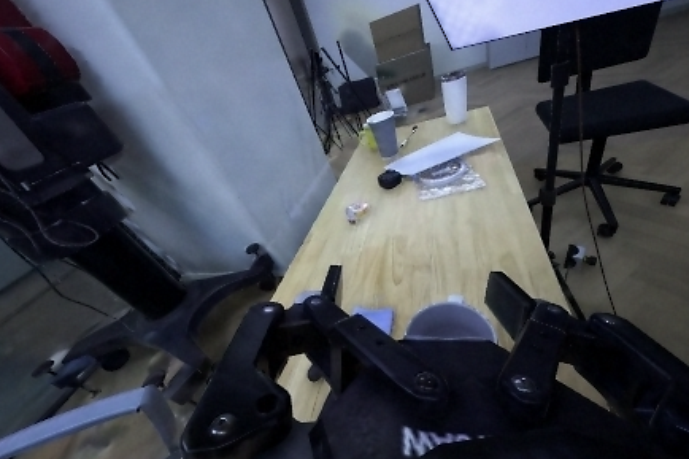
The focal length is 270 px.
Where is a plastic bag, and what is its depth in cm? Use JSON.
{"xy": [453, 169], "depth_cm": 71.1}
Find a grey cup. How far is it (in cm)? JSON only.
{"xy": [378, 127], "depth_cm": 84.5}
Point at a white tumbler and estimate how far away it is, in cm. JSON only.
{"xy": [454, 116], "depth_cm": 96.6}
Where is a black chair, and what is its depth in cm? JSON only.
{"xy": [610, 115], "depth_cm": 108.8}
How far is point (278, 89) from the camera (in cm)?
174.1
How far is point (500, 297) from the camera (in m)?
0.141
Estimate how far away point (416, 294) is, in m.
0.459
